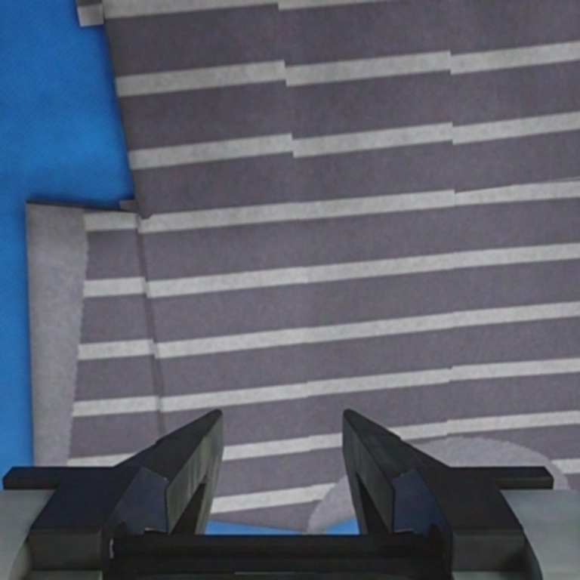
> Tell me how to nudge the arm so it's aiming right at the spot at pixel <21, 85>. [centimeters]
Left by 9.5 cm and up by 11.0 cm.
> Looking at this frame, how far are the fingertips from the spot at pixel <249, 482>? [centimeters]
Approximately 8.6 cm.
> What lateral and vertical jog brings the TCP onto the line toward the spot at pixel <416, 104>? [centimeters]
Right by 5.1 cm and up by 10.4 cm.
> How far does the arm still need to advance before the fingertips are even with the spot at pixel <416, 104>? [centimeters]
Approximately 6.3 cm.
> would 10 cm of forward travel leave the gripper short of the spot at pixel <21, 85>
No.
